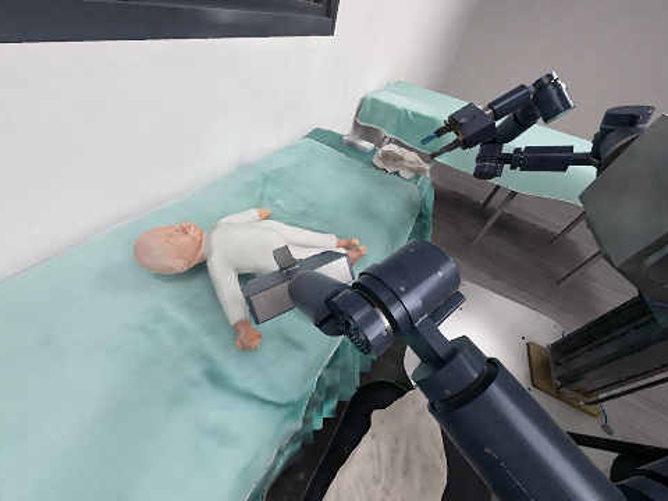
Q: Camera-to-point at (382, 167) range, in m?
A: Around 1.117m.
Q: Camera-to-folding chair at (340, 451) range, in m?
A: Around 0.615m.
Q: Camera-to-point at (220, 81) range, in m?
A: Around 0.745m.
Q: Camera-to-crumpled baby garment at (407, 159) range, in m?
A: Around 1.149m.
Q: Camera-to-point at (113, 475) range, in m?
A: Around 0.334m.
Q: Camera-to-point at (244, 162) range, in m?
A: Around 1.001m.
Q: I wonder if the point at (189, 345) is further away from the camera than the point at (348, 166). Answer yes or no.
A: No.
Q: need distance the folding chair at (340, 451) to the crumpled baby garment at (407, 159)
[m]
A: Around 1.050m.
